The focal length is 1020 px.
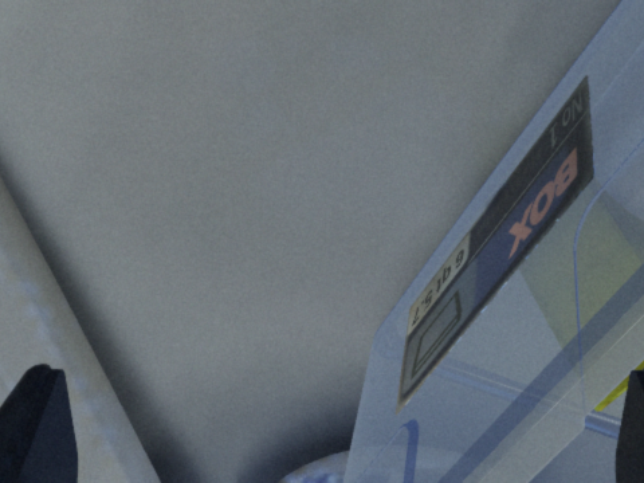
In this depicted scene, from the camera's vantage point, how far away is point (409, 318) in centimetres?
27.3

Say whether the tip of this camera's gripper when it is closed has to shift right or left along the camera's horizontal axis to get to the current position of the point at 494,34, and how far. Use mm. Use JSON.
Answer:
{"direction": "right", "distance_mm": 39}

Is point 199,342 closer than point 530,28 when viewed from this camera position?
No

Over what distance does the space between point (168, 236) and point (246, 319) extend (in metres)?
0.039

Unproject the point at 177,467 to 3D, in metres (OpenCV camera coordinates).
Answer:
(-0.051, 0.079, 0.359)

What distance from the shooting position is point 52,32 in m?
0.245

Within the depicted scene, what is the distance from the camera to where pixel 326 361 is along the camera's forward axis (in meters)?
0.319

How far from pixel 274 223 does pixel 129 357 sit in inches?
2.91

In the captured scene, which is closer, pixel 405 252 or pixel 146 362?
pixel 405 252

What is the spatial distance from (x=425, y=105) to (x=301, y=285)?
0.233 ft

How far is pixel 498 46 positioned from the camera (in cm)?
24.3

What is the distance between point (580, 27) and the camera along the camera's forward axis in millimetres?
239

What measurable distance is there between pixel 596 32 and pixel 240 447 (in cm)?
18.7

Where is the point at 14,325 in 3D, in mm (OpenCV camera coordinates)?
(-87, 24, 288)

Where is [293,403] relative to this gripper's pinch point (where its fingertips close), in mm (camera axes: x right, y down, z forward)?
(-12, 37, 241)

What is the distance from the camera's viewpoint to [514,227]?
22.6 centimetres

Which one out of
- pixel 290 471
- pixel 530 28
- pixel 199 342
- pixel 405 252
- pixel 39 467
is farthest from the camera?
pixel 290 471

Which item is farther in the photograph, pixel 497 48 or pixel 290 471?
pixel 290 471

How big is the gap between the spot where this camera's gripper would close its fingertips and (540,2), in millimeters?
166

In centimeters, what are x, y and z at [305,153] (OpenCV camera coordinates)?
(-0.4, -2.3, 26.6)

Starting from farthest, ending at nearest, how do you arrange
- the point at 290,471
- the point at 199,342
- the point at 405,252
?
1. the point at 290,471
2. the point at 199,342
3. the point at 405,252

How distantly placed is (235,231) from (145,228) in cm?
2.5

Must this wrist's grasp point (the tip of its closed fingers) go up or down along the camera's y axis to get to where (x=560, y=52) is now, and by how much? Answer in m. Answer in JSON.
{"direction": "up", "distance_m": 0.061}

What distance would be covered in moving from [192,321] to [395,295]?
0.204 ft

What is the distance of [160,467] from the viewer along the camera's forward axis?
0.359 meters

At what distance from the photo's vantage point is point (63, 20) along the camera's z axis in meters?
0.242

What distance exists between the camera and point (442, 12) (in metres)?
0.238
